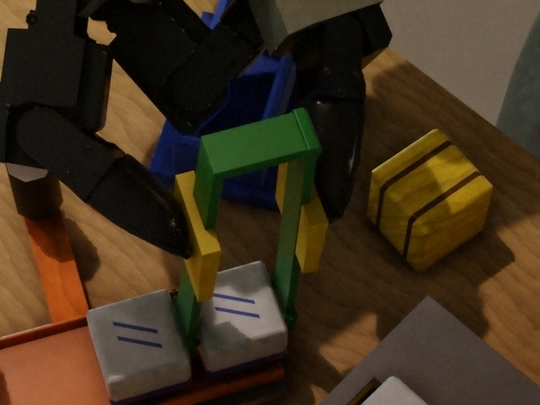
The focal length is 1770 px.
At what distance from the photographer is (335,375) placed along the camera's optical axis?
558mm

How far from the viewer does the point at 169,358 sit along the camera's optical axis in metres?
0.529

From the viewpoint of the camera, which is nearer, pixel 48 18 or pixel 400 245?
pixel 48 18

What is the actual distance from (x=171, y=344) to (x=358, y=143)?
9.1 cm

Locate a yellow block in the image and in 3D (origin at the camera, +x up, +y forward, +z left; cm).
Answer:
(434, 175), at (0.9, 56.0, -5.2)

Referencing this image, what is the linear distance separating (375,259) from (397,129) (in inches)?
1.97

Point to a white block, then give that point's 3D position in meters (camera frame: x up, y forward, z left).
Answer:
(157, 350), at (-0.044, 0.530, 0.034)

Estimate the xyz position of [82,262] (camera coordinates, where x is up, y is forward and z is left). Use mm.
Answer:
(-20, 576, 61)

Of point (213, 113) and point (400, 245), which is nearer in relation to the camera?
point (213, 113)

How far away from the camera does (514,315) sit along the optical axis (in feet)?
1.866

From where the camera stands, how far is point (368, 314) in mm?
568

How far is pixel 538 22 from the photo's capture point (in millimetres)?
774

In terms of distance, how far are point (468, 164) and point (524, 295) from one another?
47mm

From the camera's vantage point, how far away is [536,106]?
78.4 cm

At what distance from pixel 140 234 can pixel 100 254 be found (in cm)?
10.4

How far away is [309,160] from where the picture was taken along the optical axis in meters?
0.461

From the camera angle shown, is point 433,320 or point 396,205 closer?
point 433,320

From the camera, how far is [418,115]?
0.604 metres

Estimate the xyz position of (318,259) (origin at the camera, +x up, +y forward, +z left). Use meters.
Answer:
(-0.016, 0.497, -0.014)
